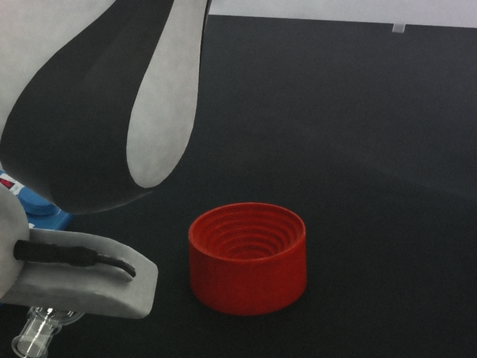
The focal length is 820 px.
### Is the red flask stand at x=243, y=279 more than 0.061 metres in width? Answer yes or no.
Yes

